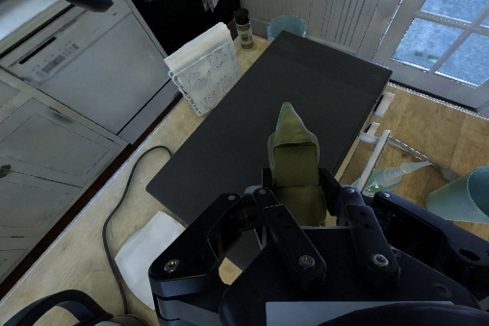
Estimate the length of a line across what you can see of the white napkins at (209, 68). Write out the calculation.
True size ≈ 15.8 cm
Endpoints: (179, 89), (235, 52)
Size in the image = √((235 − 179)² + (89 − 52)²) = 67 px
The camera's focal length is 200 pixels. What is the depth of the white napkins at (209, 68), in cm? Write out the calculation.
Distance = focal length × true size ÷ size in the image = 200 × 15.8 ÷ 67 = 47.2 cm
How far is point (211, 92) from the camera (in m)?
0.515
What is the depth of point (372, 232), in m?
0.082
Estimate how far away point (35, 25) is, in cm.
81.4
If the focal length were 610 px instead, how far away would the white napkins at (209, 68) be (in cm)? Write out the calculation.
Distance = focal length × true size ÷ size in the image = 610 × 15.8 ÷ 67 = 143.9 cm
